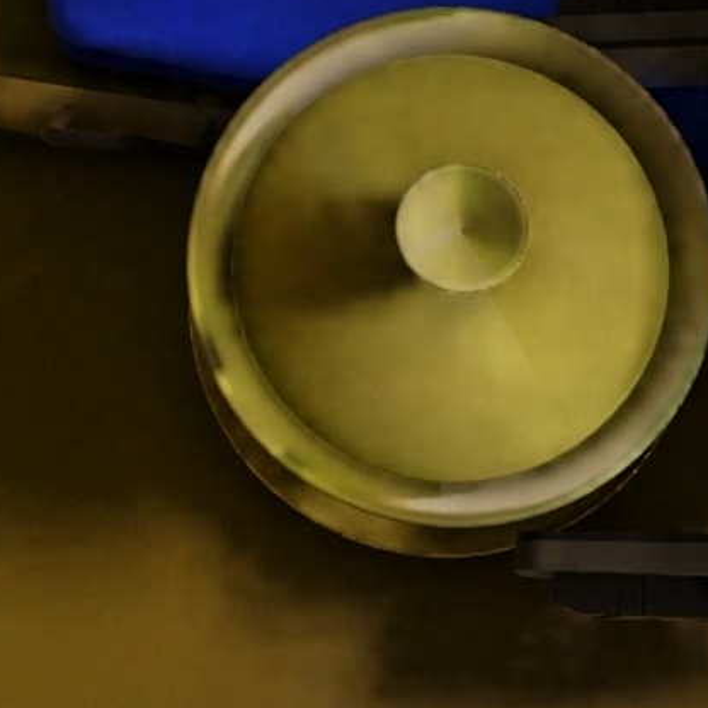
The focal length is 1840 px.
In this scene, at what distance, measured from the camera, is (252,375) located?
0.31 meters

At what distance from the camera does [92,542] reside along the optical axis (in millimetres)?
362

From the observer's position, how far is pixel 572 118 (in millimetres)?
313

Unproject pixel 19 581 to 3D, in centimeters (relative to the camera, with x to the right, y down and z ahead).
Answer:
(-6.5, 4.4, 36.0)

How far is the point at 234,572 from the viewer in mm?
361

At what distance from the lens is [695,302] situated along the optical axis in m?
0.31

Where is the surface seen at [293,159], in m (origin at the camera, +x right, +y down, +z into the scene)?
(-0.010, -0.033, 0.311)

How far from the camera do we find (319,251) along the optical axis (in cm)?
30.3

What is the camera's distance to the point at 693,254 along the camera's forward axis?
0.31 metres

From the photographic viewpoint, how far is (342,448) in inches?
12.09
